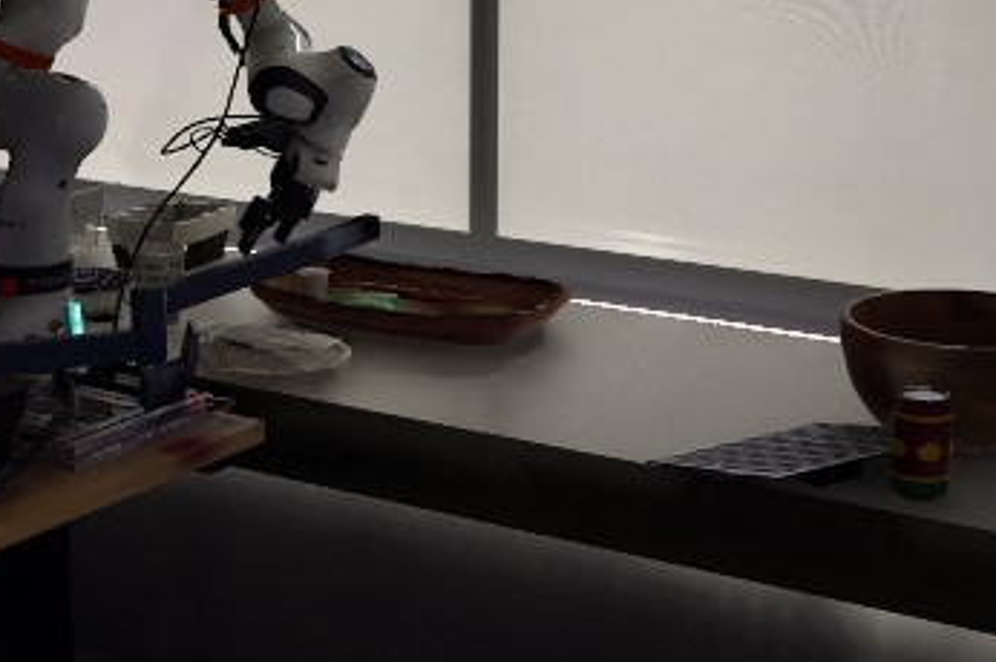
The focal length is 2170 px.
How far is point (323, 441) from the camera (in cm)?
290.1
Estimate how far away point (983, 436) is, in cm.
261.4
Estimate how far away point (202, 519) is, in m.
3.92
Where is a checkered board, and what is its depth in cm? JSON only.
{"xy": [813, 450], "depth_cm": 256.6}
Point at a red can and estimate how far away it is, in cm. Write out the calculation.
Location: (911, 415)
Edges: (918, 500), (925, 385)
Size in pixels = √((925 − 918)² + (500 − 385)²) = 115 px
True size ≈ 13.2 cm
Depth = focal length × true size ÷ size in pixels = 2170 × 13.2 ÷ 115 = 249.1 cm
